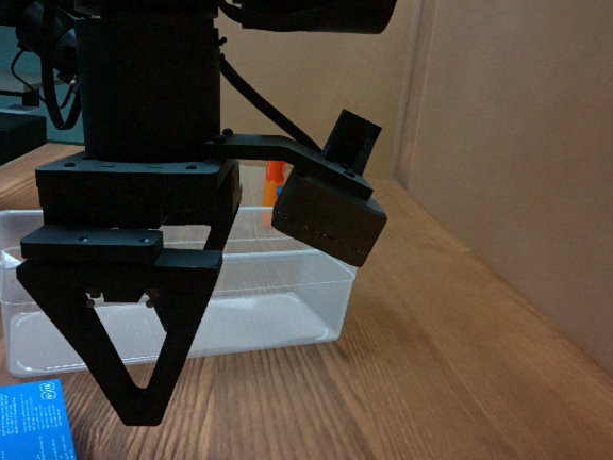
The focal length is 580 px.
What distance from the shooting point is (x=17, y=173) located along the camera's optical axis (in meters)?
1.005

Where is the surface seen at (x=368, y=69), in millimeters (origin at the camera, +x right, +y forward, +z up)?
(136, 1279, 352)

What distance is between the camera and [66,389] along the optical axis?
0.423 metres

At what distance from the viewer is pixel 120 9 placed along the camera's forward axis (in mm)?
216

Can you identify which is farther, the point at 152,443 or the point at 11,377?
the point at 11,377

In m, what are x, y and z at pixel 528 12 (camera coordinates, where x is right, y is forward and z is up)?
(0.290, 0.777, 0.285)

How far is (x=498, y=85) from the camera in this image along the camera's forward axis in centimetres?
84.7

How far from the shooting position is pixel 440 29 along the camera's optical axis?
109.7 centimetres

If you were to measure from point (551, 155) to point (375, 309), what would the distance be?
11.00 inches

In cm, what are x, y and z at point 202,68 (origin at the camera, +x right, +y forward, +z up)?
(-4.1, 22.3, 6.3)

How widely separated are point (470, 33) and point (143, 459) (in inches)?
33.16

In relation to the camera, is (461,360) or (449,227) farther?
(449,227)

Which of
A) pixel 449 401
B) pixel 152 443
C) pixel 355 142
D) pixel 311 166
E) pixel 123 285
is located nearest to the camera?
pixel 123 285

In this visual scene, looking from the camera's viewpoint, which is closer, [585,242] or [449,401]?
[449,401]

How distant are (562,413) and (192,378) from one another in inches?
11.91

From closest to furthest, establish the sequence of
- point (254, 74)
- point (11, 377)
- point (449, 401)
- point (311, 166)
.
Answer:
point (311, 166) < point (11, 377) < point (449, 401) < point (254, 74)

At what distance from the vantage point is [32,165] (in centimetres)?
107.0

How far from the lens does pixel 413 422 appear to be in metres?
0.444

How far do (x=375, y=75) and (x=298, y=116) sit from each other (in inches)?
7.50

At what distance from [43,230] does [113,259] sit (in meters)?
0.035

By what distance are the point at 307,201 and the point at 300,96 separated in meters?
1.091

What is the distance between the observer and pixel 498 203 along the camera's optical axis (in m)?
0.819

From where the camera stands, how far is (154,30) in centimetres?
20.8
